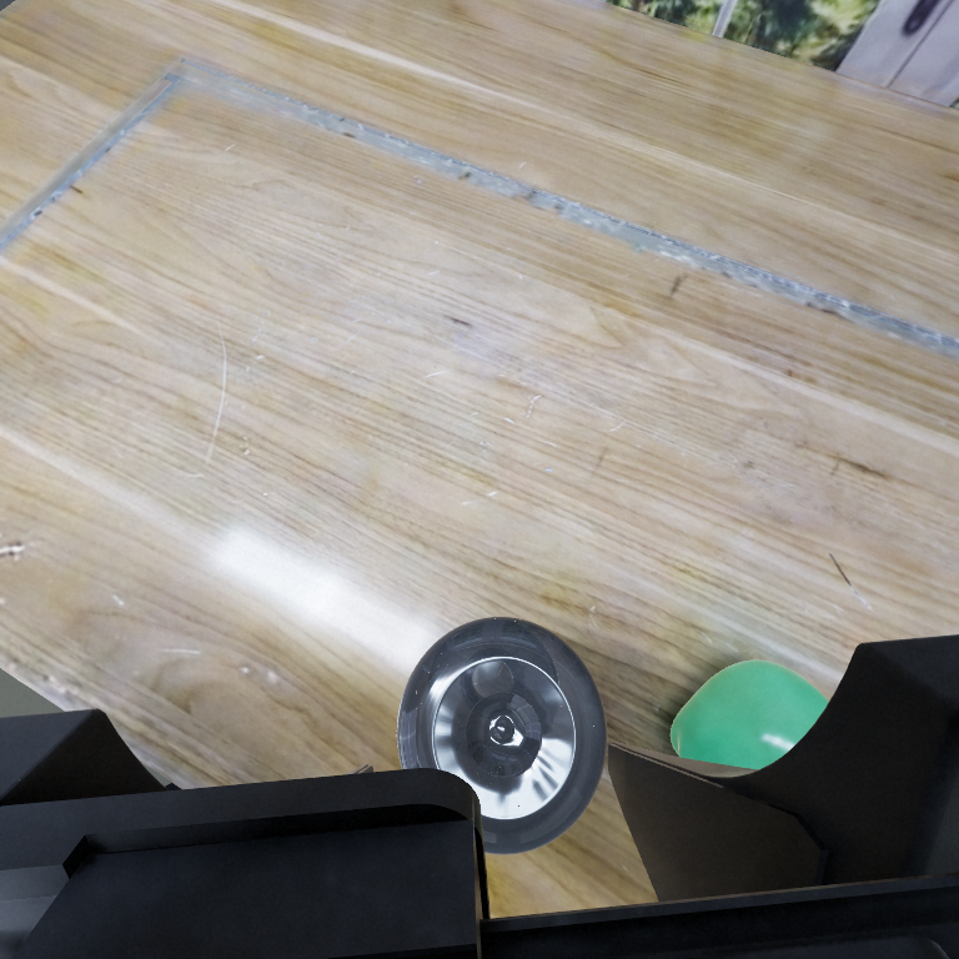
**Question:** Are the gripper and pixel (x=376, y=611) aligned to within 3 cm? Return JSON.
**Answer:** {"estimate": false}

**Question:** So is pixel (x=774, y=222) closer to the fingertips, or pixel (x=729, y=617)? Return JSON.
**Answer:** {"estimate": "pixel (x=729, y=617)"}

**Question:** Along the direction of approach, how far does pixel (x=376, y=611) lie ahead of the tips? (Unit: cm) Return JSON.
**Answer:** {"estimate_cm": 12.7}

